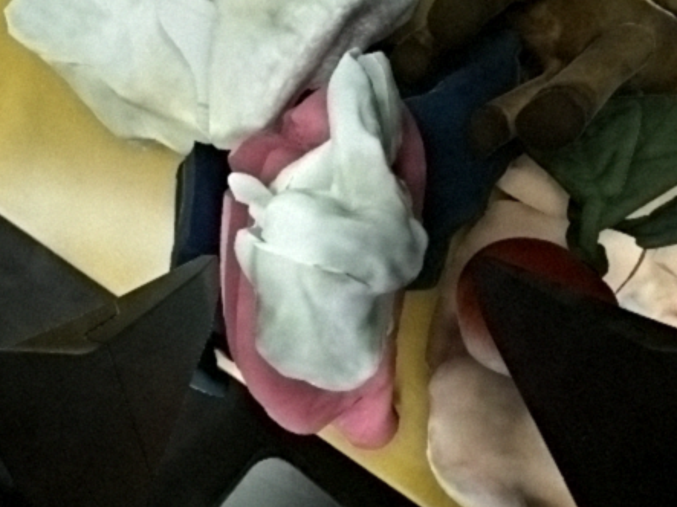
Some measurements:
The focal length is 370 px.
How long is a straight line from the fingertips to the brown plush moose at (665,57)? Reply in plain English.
The brown plush moose is located 23.6 cm from the end effector's fingertips.
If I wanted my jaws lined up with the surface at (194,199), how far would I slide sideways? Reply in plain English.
The off-center distance of the surface at (194,199) from the gripper centerline is 7.7 cm left.
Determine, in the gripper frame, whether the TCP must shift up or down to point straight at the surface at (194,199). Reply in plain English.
To aim directly at the surface at (194,199), the end effector must shift, in its own frame, down.
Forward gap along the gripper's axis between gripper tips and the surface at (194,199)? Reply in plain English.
Along the tool axis, the surface at (194,199) sits beyond the tool tip by 9.9 cm.
